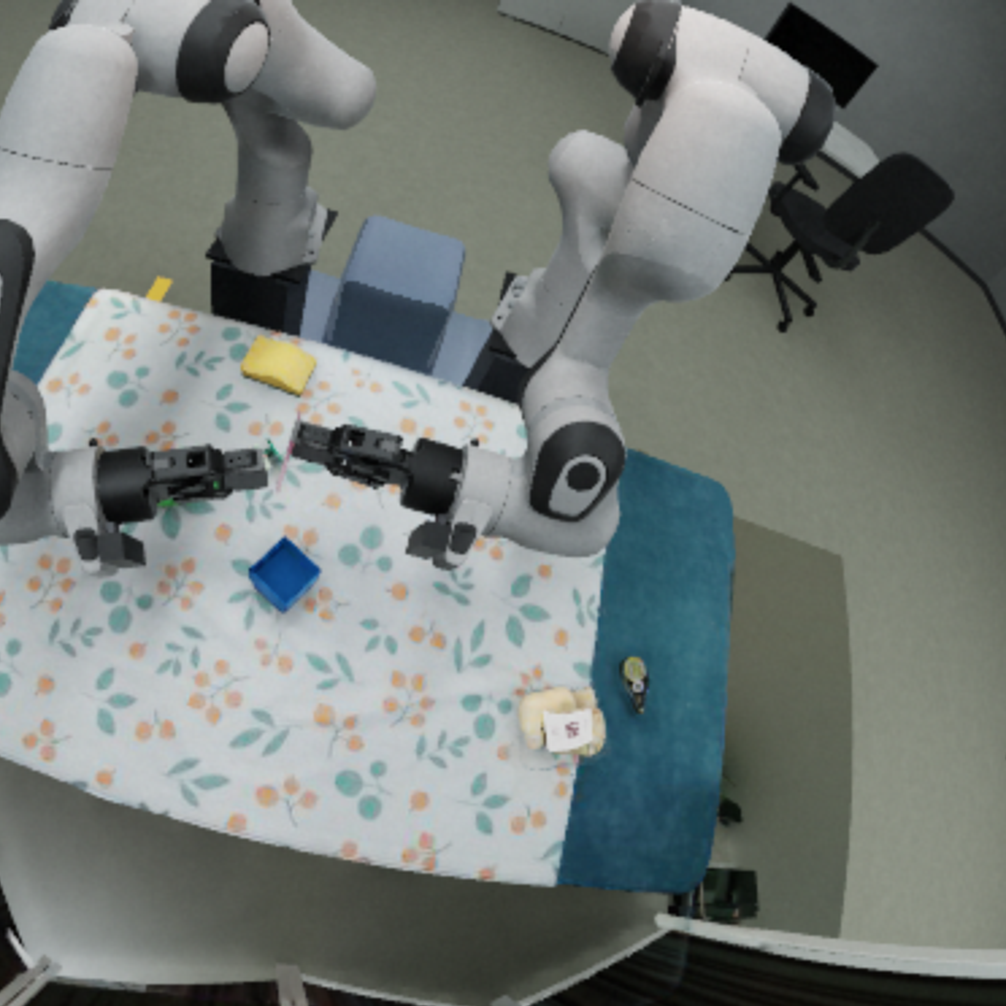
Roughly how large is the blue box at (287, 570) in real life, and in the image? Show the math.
Real size ≈ 7.1 cm
Edges: (262, 596), (304, 554)
Size in pixels = √((304 - 262)² + (596 - 554)²) = 59 px
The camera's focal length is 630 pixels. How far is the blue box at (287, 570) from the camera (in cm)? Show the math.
Depth = focal length × real size / size in pixels = 630 × 7.1 / 59 = 75.8 cm
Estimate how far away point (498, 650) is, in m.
0.802
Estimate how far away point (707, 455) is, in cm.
207.7
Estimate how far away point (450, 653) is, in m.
0.784
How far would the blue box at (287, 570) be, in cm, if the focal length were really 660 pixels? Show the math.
Depth = focal length × real size / size in pixels = 660 × 7.1 / 59 = 79.4 cm
